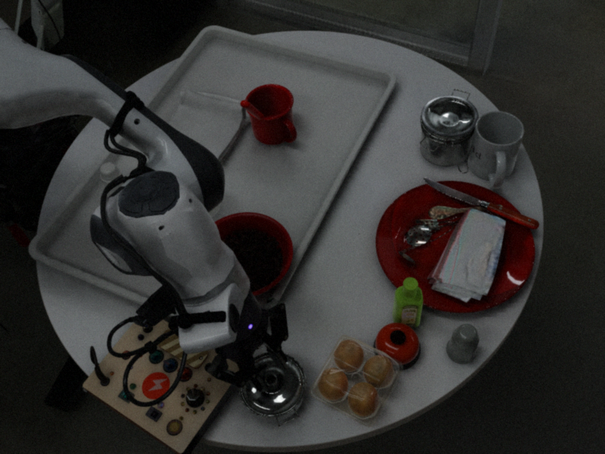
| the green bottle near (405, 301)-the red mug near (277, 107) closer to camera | The green bottle |
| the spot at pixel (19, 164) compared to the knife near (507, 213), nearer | The knife near (507, 213) |
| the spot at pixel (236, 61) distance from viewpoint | 1.39 meters |
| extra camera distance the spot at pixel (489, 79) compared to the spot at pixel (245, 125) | 1.07 meters |
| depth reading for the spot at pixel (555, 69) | 2.34 meters |
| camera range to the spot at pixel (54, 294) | 1.10 meters |
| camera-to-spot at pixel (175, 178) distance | 0.70 meters |
